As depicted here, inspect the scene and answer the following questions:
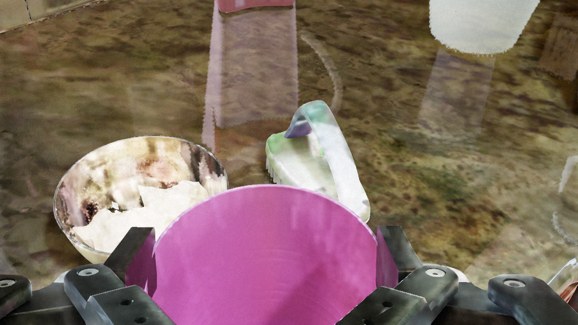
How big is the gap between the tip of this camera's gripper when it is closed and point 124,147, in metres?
0.291

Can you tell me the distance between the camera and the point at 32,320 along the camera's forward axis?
14.2 centimetres

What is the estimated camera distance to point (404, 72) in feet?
2.164

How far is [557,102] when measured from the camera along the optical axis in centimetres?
62.4

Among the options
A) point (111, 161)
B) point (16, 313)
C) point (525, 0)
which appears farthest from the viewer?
point (525, 0)

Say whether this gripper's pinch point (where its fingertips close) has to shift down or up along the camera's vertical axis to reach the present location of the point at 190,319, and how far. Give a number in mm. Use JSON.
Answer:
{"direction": "down", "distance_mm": 31}

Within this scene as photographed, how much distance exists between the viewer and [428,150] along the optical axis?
56.0cm

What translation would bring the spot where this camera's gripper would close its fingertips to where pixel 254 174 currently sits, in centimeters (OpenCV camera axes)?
(-2.4, -1.8, 32.2)

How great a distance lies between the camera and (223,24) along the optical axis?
0.729 metres

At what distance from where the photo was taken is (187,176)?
47.8 cm

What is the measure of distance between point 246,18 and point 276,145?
0.935 ft

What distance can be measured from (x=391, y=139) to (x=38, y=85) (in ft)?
1.214

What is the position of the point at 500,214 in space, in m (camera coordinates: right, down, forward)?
(0.179, 0.044, 0.500)

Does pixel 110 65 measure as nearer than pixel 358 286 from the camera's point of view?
No

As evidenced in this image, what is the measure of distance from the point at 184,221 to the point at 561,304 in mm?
123

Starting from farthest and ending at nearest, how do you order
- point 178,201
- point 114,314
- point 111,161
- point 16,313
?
point 111,161, point 178,201, point 16,313, point 114,314

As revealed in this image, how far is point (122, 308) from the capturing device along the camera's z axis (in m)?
0.122

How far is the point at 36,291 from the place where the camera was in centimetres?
15.2

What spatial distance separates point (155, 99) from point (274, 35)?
18.2 cm

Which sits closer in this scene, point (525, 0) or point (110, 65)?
point (110, 65)

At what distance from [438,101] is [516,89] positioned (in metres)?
0.093

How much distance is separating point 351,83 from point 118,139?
251 millimetres

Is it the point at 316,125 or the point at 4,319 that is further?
the point at 316,125

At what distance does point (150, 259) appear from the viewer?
0.613 ft

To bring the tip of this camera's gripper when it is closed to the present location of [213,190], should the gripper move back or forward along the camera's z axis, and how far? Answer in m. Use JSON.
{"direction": "forward", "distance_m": 0.256}

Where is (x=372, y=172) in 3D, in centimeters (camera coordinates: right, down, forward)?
(7.6, 0.9, 53.4)

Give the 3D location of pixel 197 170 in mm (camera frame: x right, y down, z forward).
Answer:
(-73, 7, 471)
